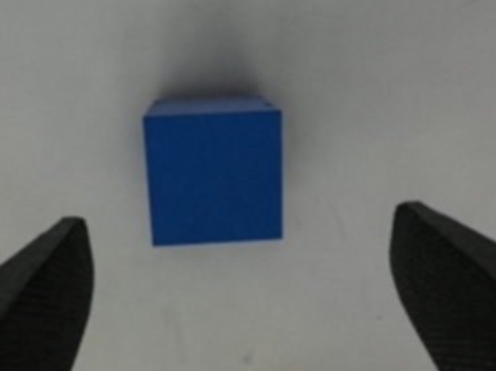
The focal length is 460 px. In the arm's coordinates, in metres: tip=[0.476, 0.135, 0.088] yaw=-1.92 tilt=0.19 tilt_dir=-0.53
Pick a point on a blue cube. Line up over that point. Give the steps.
Blue cube: pixel (200, 187)
Spot straight below the gripper: (226, 186)
Offset right in the picture ≈ -0.009 m
Offset up in the picture ≈ 0.000 m
Picture right, in the arm's axes = (cos(yaw), sin(yaw)) = (cos(-1.92), sin(-1.92)) = (-0.342, -0.940)
Picture up, in the arm's axes = (-sin(yaw), cos(yaw)) = (0.940, -0.342)
Move = offset right × picture right + offset up × picture up = -0.009 × (-0.342, -0.940) + 0.000 × (0.940, -0.342) = (0.003, 0.008) m
New position = tip + move = (0.476, 0.135) + (0.003, 0.008) = (0.479, 0.143) m
Distance to move = √(0.003² + 0.008²) = 0.009 m
Lined up to begin with (within 0.02 m)? 0.009 < 0.02, so yes
